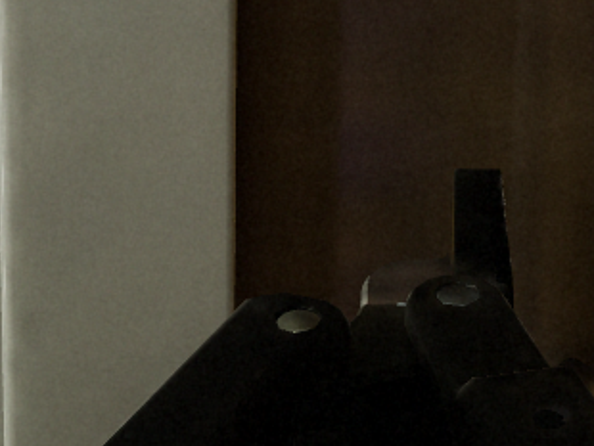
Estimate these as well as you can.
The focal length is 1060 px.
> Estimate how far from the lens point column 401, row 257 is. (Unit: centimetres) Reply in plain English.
Looking through the camera, point column 401, row 257 is about 22.5 cm away.
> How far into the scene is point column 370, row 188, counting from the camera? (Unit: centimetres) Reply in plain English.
Relative to the camera, point column 370, row 188 sits at a depth of 22.0 cm.
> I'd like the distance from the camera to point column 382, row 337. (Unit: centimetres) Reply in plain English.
From the viewpoint of this photo, point column 382, row 337 is 12.6 cm away.
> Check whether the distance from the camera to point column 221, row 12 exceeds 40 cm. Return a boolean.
false
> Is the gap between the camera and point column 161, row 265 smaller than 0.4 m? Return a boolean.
true
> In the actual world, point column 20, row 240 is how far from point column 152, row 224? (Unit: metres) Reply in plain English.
The distance of point column 20, row 240 from point column 152, row 224 is about 0.021 m.
